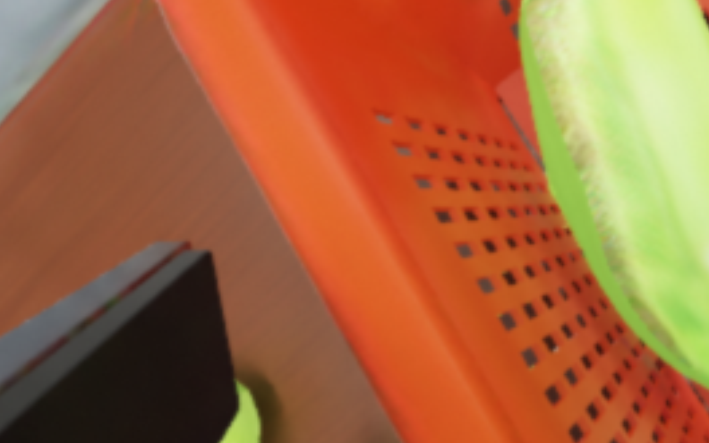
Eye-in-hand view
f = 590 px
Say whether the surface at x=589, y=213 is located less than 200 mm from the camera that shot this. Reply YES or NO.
YES
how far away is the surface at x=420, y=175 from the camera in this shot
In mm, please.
I'd estimate 112 mm.
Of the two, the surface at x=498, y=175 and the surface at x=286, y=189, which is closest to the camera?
The surface at x=286, y=189, it seems.
